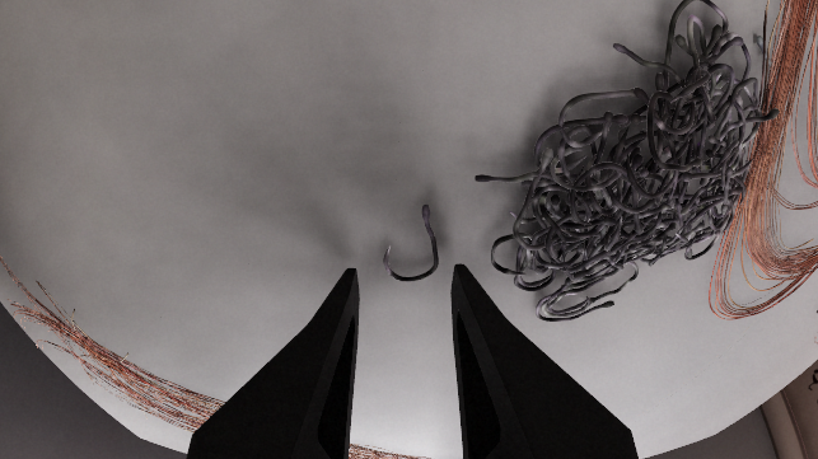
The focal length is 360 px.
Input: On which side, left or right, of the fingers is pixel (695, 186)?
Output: right
